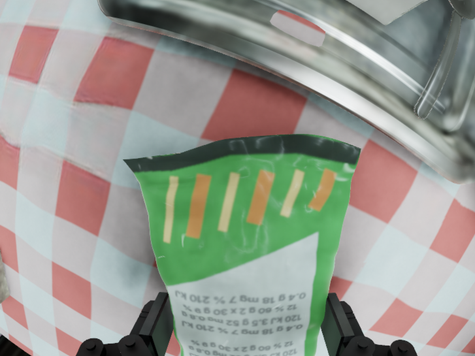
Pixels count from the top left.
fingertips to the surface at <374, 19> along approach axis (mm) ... 9
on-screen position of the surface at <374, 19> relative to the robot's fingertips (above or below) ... above
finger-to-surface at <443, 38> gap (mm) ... 203
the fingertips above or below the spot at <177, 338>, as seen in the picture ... above
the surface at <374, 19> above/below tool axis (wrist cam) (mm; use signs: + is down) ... -162
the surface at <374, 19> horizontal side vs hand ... right
